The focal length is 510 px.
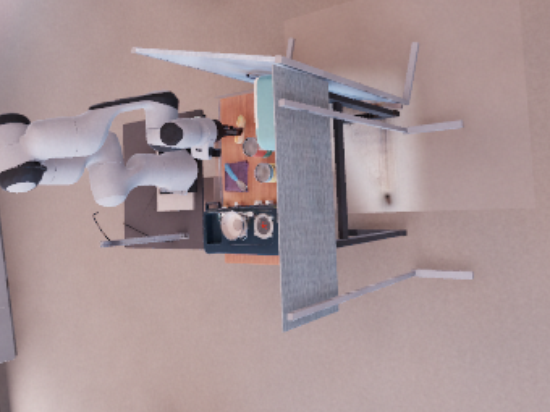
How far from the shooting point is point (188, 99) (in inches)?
118.36

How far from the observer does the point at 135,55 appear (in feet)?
10.854

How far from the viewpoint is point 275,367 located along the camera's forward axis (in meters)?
2.651

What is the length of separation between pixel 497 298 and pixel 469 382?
0.362 metres

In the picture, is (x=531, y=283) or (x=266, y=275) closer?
(x=531, y=283)

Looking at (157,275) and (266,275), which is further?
(157,275)

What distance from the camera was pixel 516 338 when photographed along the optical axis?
191.9 centimetres

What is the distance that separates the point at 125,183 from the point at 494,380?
1.558 metres

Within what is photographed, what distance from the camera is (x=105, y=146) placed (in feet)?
5.431

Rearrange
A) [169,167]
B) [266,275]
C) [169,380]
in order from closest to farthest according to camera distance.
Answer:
[169,167] → [266,275] → [169,380]

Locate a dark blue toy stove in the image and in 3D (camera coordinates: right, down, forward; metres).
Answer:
[215, 241], at (-0.209, 0.122, 1.864)

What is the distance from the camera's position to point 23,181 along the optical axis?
136.0 cm

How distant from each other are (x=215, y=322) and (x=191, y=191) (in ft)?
3.917

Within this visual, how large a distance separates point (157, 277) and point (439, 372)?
5.841 ft

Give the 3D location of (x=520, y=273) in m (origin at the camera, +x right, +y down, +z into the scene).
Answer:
(0.933, 0.256, 1.899)

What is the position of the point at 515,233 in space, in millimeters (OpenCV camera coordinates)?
(922, 103, 1902)

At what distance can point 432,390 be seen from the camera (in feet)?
7.013

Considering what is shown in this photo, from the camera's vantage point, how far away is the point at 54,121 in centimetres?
135.5
